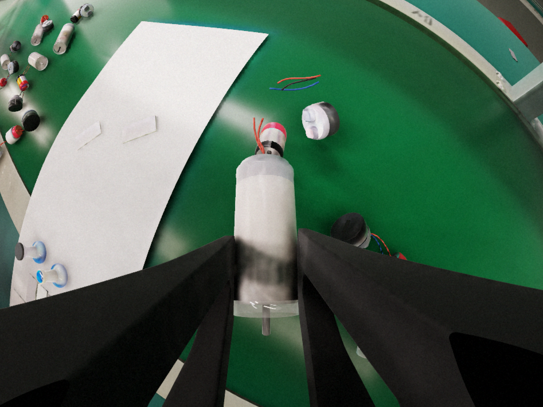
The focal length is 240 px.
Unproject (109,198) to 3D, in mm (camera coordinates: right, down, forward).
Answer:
(-116, -4, 144)

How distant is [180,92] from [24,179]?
19.6 centimetres

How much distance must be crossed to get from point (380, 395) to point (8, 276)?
36.4 cm

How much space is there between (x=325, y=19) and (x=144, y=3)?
22.8 cm

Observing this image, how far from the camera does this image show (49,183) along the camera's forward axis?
0.473 feet

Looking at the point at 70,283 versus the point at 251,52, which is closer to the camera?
the point at 70,283

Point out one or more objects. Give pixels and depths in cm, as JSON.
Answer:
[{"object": "motor assembly", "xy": [30, 119], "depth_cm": 14.6}, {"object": "long white sheet", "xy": [105, 236], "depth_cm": 13.8}, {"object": "spool-shaped peg", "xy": [39, 258], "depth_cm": 12.6}]

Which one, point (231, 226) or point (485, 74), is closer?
point (231, 226)

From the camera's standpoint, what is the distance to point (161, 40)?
17.7 centimetres

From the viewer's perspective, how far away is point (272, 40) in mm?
179

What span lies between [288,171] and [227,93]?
0.399 feet

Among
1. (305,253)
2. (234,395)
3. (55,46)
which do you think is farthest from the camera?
(55,46)

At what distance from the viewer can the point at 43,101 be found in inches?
6.65

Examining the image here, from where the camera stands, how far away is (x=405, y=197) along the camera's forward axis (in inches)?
6.08

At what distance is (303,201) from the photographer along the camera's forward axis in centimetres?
15.2

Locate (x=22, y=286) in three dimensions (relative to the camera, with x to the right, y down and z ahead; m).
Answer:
(-0.234, 0.080, 0.126)

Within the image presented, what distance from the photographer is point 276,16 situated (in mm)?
187

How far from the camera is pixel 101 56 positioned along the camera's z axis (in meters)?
0.18
